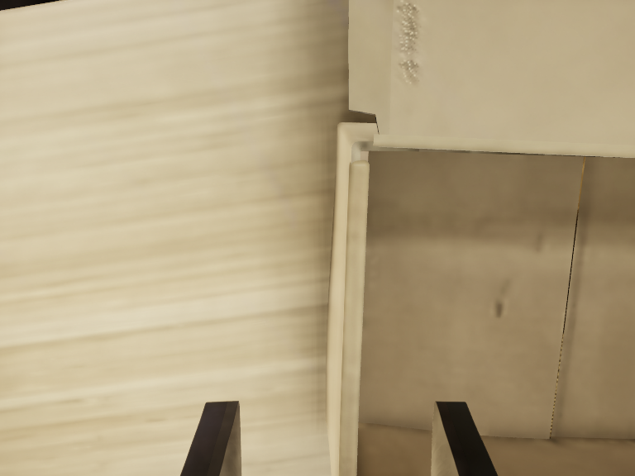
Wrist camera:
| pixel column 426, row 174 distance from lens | 309 millimetres |
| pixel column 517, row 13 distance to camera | 201 millimetres |
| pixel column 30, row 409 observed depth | 348 millimetres |
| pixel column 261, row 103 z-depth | 306 millimetres |
